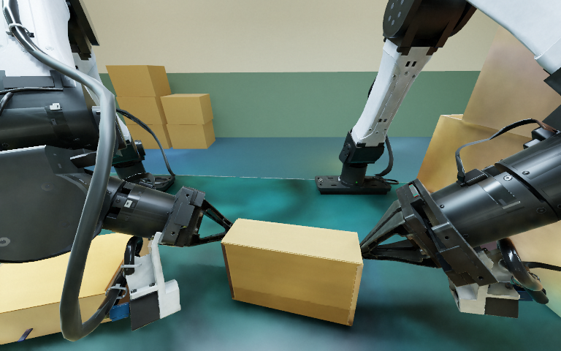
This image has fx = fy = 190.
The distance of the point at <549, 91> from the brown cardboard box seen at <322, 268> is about 39.3 centimetres.
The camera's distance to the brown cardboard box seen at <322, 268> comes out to 21.6 centimetres.
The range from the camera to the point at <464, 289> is 19.9 centimetres.
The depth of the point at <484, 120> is 33.9 centimetres.
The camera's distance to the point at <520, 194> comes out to 14.5 centimetres.
